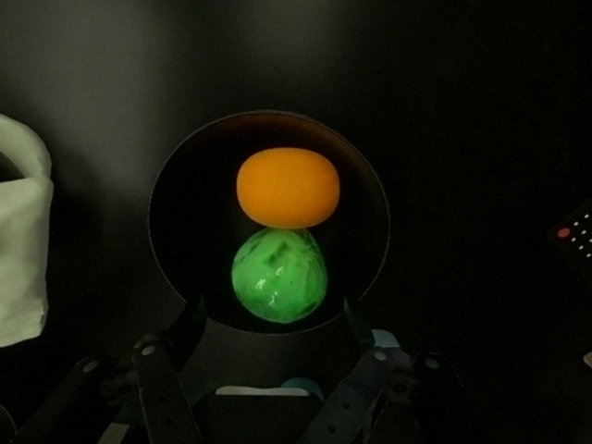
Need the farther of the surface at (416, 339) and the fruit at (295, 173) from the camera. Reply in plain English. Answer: The more distant is the surface at (416, 339).
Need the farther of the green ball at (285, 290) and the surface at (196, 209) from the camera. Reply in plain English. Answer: The more distant is the surface at (196, 209).
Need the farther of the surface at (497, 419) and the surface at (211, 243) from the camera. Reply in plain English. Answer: The more distant is the surface at (497, 419).
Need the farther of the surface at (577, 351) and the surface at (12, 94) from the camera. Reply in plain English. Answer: The more distant is the surface at (577, 351).
